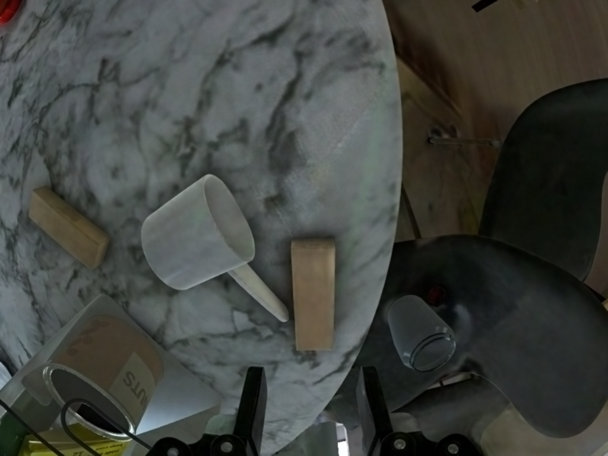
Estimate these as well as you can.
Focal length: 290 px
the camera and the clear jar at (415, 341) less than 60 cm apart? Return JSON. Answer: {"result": true}
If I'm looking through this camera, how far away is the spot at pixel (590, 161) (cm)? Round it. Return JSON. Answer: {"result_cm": 43}
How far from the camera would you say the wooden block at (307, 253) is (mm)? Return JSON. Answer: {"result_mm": 160}
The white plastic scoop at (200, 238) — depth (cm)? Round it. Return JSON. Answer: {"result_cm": 12}
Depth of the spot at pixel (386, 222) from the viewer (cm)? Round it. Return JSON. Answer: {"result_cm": 17}
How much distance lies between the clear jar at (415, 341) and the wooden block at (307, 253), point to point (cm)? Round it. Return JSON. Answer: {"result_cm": 34}
